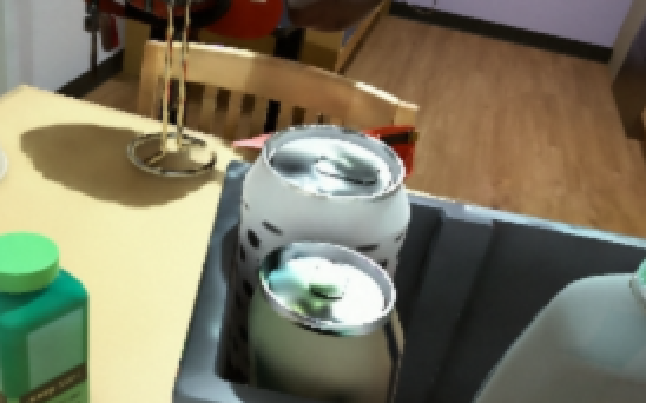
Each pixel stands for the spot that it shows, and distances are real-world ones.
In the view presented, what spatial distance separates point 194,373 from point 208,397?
0.011 m

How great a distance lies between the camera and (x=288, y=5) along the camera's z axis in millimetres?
1040

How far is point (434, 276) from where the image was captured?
1.152ft

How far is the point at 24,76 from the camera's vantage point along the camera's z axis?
255.6cm

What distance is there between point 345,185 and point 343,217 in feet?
0.060

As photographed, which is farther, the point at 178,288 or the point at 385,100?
the point at 385,100

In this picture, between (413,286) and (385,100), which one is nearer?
(413,286)

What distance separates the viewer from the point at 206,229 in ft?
3.036

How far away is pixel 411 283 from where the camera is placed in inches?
14.27

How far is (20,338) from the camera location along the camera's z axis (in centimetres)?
49.0

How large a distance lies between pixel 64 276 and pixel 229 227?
285 millimetres

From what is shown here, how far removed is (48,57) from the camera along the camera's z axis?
8.817 feet

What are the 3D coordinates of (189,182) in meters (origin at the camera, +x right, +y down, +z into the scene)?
(-0.193, -0.027, 1.022)

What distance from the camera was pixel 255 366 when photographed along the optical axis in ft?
0.781

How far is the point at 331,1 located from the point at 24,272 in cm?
66.7

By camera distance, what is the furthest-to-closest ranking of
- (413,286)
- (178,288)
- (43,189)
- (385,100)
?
(385,100), (43,189), (178,288), (413,286)

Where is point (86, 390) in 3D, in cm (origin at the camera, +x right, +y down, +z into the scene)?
(-20.3, 16.1, 58.4)
